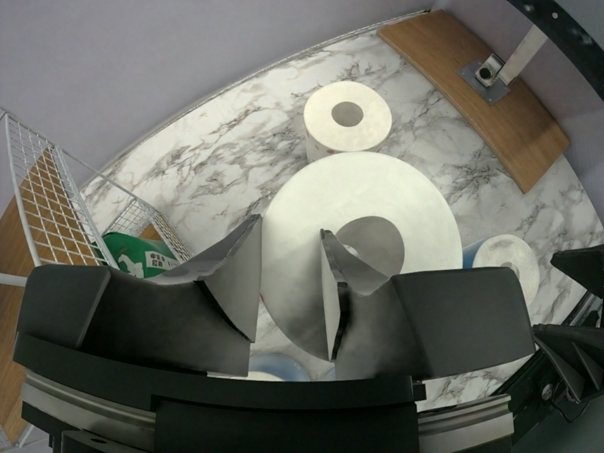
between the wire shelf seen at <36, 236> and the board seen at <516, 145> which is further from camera board
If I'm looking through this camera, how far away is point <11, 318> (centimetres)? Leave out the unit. 16.7
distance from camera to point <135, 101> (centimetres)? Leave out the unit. 41.2
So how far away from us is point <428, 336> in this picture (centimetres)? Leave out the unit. 3.1
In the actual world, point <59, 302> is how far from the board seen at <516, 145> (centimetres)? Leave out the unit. 61.1
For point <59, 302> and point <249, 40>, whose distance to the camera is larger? point <249, 40>
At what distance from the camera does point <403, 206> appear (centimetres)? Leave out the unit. 14.6
